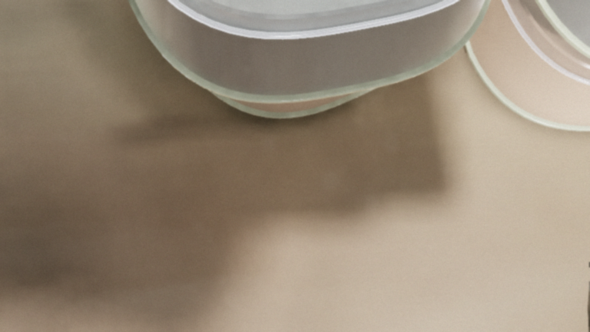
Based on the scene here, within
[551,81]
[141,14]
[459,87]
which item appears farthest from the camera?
[459,87]

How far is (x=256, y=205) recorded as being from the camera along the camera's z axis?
0.660 ft

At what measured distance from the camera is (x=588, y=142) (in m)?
0.21

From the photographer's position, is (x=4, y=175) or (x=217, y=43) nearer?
(x=217, y=43)

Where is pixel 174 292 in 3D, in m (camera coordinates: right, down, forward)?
(-0.036, 0.038, 0.193)

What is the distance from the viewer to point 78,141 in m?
0.20

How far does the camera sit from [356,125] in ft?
0.69

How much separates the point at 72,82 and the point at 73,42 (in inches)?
0.55

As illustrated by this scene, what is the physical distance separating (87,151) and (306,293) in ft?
0.27

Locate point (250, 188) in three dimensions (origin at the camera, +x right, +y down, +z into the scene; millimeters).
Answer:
(-14, 7, 202)

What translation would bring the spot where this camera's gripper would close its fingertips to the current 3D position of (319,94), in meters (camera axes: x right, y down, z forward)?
(0.010, -0.027, 0.059)

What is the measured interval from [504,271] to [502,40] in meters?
0.07

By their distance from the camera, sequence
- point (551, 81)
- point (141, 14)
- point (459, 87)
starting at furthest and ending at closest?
1. point (459, 87)
2. point (551, 81)
3. point (141, 14)

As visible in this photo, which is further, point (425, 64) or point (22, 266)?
point (22, 266)

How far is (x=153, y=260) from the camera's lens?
196 mm

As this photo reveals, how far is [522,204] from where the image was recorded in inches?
8.07

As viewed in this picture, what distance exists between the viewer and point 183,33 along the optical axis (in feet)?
0.46

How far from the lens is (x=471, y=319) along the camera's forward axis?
19.5 centimetres

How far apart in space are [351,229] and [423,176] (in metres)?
0.03

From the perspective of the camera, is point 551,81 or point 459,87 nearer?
point 551,81

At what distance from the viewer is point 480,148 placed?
20.9 centimetres

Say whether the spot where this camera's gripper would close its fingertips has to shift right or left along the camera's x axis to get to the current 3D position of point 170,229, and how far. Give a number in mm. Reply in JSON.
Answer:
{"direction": "left", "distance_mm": 35}

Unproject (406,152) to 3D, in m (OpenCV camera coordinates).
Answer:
(0.036, -0.004, 0.208)

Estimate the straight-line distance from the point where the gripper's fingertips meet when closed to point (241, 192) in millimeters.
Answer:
107

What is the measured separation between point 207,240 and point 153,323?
0.094ft

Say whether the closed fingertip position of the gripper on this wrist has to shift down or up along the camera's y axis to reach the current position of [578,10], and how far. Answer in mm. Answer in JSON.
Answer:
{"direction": "up", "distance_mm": 47}

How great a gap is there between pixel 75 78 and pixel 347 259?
104 mm
